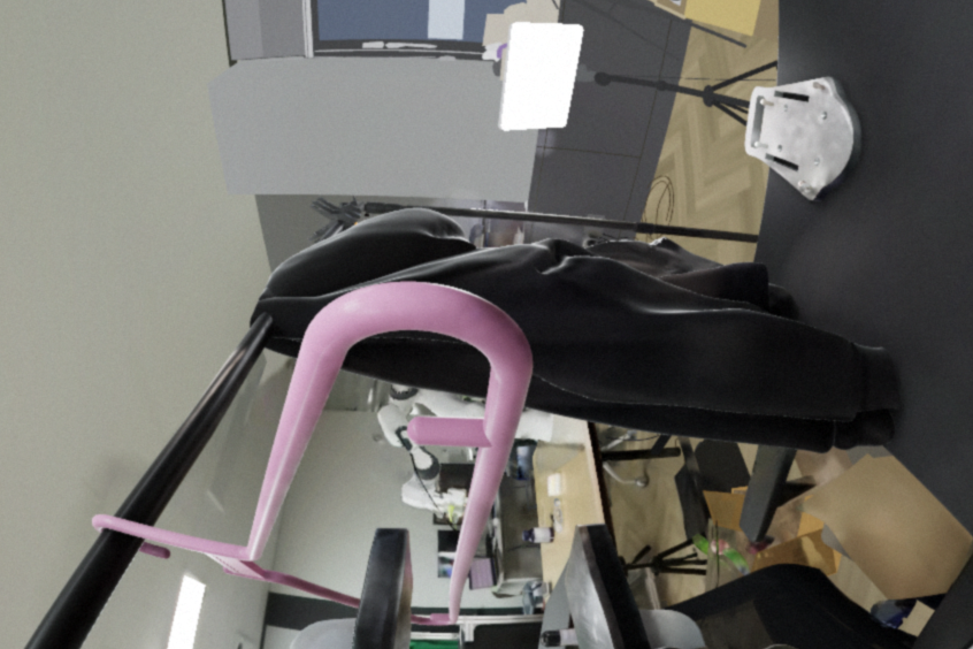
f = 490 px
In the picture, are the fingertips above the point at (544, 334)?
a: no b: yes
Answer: a
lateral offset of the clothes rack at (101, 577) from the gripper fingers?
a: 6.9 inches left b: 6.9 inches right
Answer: a
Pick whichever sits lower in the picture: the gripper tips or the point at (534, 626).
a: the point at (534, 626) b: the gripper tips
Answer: a
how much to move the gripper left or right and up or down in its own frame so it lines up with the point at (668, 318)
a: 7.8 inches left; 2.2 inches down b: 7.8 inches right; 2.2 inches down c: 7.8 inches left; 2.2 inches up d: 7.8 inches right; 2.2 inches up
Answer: b
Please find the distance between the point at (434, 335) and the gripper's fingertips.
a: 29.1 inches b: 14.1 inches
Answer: b
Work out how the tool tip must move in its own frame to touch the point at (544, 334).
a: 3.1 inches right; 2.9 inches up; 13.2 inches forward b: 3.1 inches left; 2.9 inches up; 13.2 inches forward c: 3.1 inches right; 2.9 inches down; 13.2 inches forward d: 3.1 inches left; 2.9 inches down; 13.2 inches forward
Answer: c
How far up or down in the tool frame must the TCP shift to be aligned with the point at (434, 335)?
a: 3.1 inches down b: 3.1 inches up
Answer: a
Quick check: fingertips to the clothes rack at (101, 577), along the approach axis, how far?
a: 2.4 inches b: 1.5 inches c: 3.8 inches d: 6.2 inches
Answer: b
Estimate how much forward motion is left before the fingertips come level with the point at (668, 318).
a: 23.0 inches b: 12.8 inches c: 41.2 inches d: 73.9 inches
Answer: b
